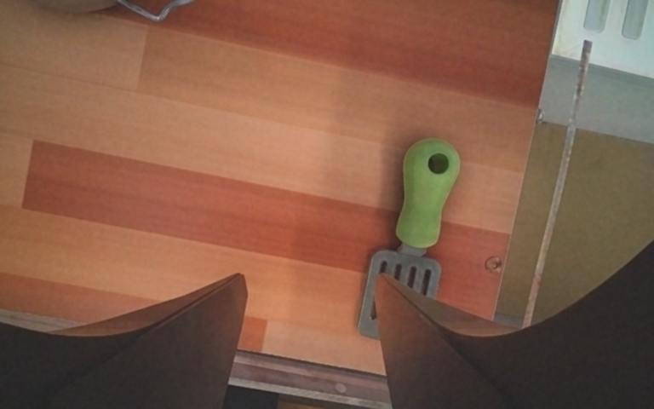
Input: How far ahead of the fingertips is the spatula, measured along the gripper's pointing direction? (in cm) Answer in JSON.
Output: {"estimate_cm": 4.0}
Input: How far ahead of the fingertips is the spot at pixel (143,86), measured along the gripper's pointing direction? (in cm) Answer in JSON.
Output: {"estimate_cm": 7.7}
Input: How far ahead of the fingertips is the spot at pixel (169,106), measured along the gripper's pointing direction? (in cm) Answer in JSON.
Output: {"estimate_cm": 7.2}
